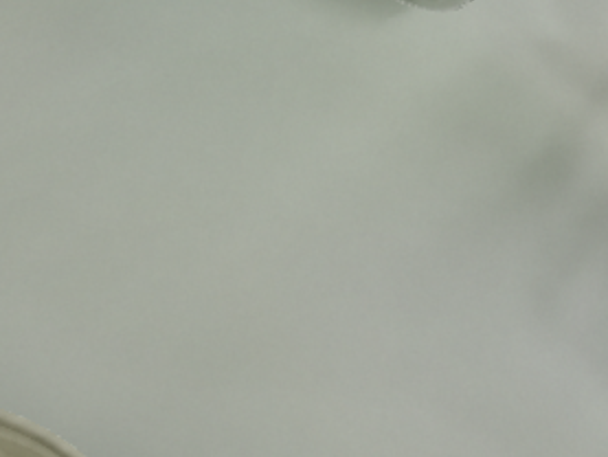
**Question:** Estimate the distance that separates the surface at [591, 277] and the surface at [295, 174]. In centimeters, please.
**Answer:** It comes to 16.9 cm.

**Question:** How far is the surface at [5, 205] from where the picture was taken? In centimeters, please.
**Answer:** Maybe 26.4 cm.

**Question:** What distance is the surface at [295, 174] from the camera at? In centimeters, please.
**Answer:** I'd say 32.4 cm.

